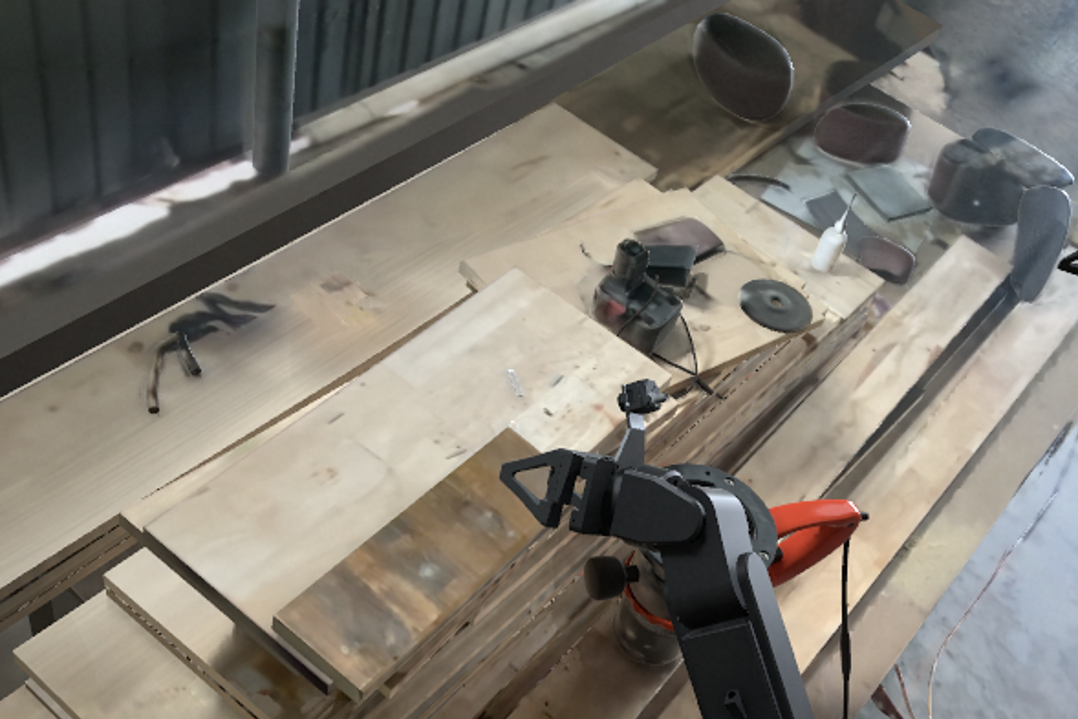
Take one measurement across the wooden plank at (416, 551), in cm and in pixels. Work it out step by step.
Physical size ≈ 10.4 cm
Endpoints: (389, 522), (466, 605)
Size in the image = √((466 - 389)² + (605 - 522)²) = 113 px
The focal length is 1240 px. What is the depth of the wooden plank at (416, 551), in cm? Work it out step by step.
Distance from the camera = focal length · physical size / size in the image = 1240 · 10.4 / 113 = 114.1 cm
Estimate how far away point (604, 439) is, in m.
1.293
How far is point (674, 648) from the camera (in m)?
1.454
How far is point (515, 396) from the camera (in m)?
1.295
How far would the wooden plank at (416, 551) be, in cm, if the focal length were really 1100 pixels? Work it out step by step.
Distance from the camera = focal length · physical size / size in the image = 1100 · 10.4 / 113 = 101.2 cm
